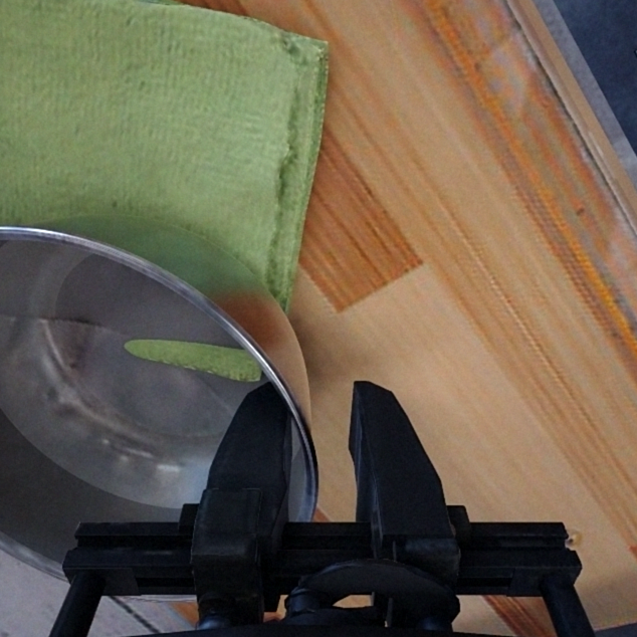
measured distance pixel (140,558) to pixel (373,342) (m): 0.093
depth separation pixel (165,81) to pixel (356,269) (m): 0.022
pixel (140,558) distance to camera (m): 0.103
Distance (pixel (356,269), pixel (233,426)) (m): 0.062
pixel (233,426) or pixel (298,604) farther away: pixel (233,426)
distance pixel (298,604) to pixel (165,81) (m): 0.124
